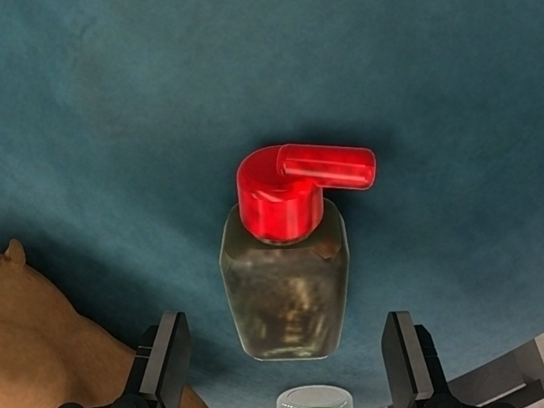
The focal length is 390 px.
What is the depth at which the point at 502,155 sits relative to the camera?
0.132 meters

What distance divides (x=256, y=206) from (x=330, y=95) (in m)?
0.043

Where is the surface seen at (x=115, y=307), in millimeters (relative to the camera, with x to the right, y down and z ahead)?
(-90, 59, 205)

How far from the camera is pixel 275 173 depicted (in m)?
0.115

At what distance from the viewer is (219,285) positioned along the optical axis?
186 mm

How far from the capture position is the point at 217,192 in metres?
0.148

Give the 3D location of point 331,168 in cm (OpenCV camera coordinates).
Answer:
(1.7, -1.0, 11.0)

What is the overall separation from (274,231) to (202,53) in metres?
0.059

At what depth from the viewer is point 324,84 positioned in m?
0.118

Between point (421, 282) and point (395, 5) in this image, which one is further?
point (421, 282)

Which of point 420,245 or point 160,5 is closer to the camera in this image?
point 160,5

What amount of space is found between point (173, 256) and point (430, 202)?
0.377ft

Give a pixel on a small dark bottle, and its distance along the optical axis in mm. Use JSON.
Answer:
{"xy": [288, 272], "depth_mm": 127}

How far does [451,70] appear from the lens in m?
0.112

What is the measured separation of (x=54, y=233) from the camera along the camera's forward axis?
167 millimetres

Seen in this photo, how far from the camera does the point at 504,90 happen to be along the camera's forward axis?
11.5 centimetres

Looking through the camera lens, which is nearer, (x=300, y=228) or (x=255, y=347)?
(x=300, y=228)

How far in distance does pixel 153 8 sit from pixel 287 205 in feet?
0.237
